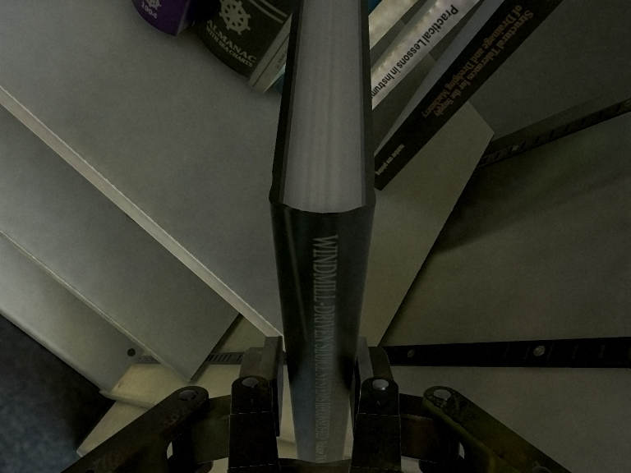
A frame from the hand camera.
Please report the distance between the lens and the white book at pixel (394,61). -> 31.2 cm.
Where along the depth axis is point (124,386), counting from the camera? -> 91.3 cm.
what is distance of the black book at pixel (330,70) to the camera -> 15.5 cm.
